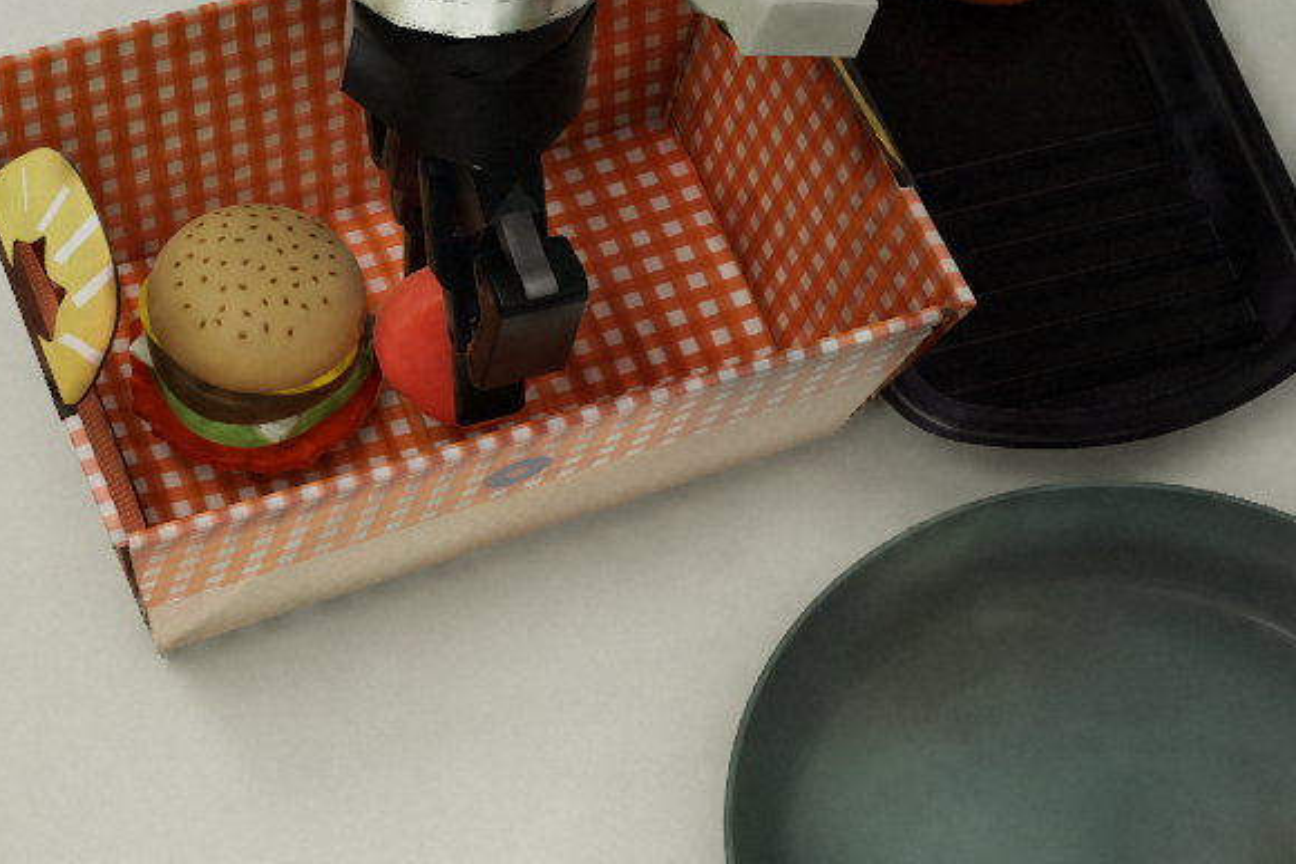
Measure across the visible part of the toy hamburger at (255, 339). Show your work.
True size ~ 8.1 cm
Opposite edges: (255, 203), (255, 473)
Size in pixels = 473 - 203 = 270 px
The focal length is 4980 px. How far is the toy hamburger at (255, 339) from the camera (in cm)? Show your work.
Distance from the camera = focal length * true size / size in pixels = 4980 * 8.1 / 270 = 149.4 cm
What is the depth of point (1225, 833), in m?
1.475
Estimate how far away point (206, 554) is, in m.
1.425
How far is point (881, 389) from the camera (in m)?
1.521
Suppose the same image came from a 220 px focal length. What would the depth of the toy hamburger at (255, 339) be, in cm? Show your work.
Distance from the camera = focal length * true size / size in pixels = 220 * 8.1 / 270 = 6.6 cm
